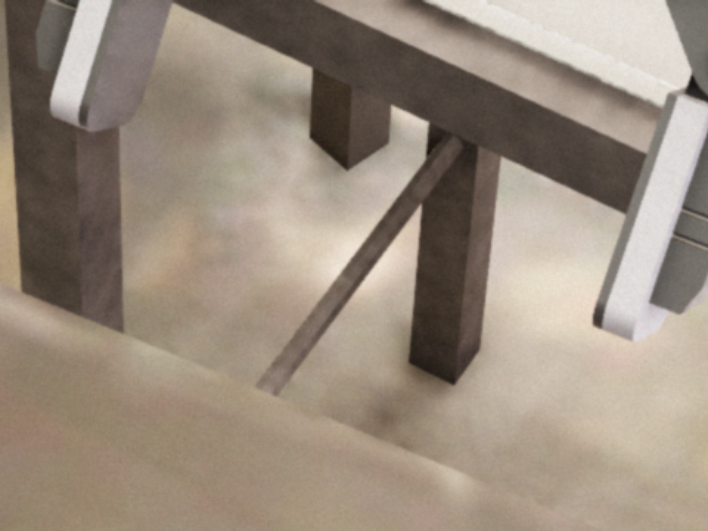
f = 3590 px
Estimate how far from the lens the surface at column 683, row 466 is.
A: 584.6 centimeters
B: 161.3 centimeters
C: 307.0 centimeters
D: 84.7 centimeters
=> B
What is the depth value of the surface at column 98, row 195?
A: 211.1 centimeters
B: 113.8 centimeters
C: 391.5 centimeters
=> B
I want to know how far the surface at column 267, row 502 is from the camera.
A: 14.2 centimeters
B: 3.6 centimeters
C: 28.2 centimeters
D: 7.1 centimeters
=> C
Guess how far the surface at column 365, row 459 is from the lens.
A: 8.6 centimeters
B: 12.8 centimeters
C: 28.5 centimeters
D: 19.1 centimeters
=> C
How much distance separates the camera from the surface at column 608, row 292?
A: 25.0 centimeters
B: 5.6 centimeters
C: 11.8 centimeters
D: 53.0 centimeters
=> D
